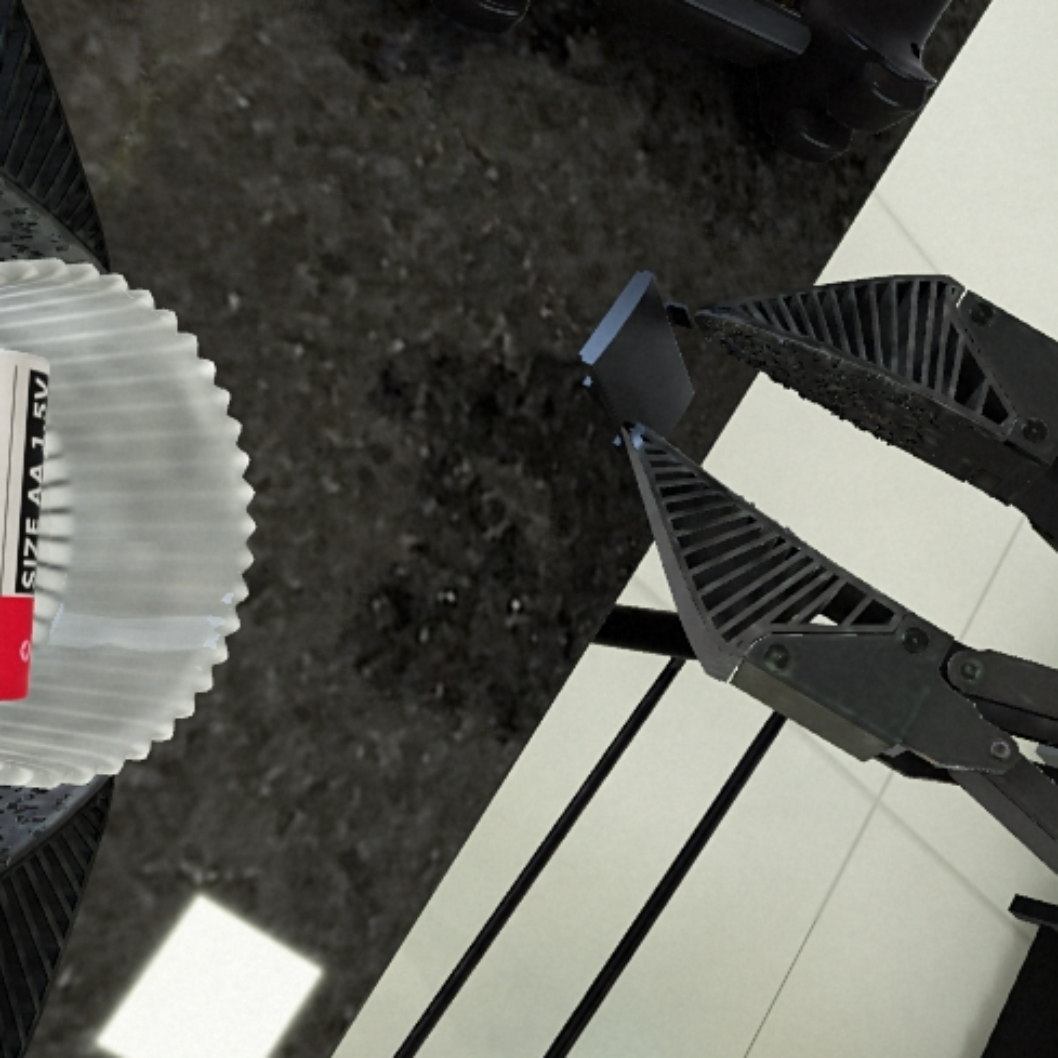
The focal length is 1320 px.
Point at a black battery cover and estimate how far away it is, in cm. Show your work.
Location: (654, 364)
Endpoints: (608, 417), (686, 305)
Size in the image = sqrt((686 - 608)**2 + (417 - 305)**2) = 136 px
Real size ~ 2.8 cm
Depth = focal length * real size / size in the image = 1320 * 2.8 / 136 = 27.2 cm
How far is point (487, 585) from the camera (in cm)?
29.2
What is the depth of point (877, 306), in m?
0.275
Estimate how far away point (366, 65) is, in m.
0.276
